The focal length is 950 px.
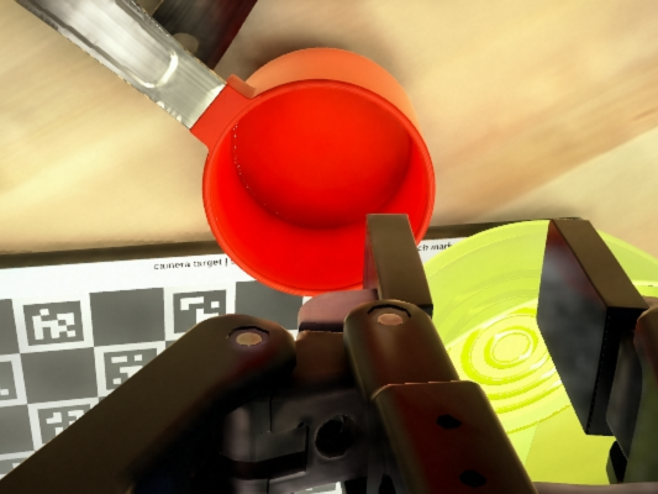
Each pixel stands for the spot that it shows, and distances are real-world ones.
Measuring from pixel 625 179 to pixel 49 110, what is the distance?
16.7cm

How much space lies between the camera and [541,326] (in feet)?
0.563

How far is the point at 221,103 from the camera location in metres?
0.205

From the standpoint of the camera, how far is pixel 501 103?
259mm

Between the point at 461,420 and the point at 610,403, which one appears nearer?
the point at 461,420

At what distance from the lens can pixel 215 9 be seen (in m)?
0.210

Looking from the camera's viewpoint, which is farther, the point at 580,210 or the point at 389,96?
the point at 580,210

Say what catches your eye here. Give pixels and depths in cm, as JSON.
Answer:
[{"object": "red container", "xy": [268, 131], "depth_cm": 24.2}]

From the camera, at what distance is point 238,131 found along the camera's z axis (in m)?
0.242

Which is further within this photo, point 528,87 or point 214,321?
point 528,87

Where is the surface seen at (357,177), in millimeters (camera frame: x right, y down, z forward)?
(7, -18, 247)

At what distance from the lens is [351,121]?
24.1 cm

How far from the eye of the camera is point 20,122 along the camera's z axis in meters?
0.232

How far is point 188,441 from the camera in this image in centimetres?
10.3

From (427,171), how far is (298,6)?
5.4 cm

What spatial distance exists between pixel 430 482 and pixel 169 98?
13.8 cm

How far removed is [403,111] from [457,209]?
0.077m

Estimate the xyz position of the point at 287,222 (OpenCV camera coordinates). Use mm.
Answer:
(-11, -6, 252)
